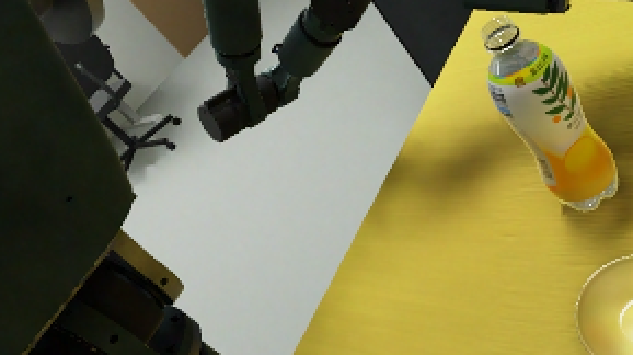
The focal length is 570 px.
The 3D distance between point (86, 242) and point (259, 321) comes to 156.2 cm.
Checking point (515, 139) against point (279, 329), the farther from the camera turns out to be point (279, 329).
Straight-line distance, point (415, 180) to point (279, 329): 130.4 cm.
In this image, the depth of point (64, 255) is roughly 48.0 cm.
Point (415, 180) appears at a camera distance of 70.7 cm.
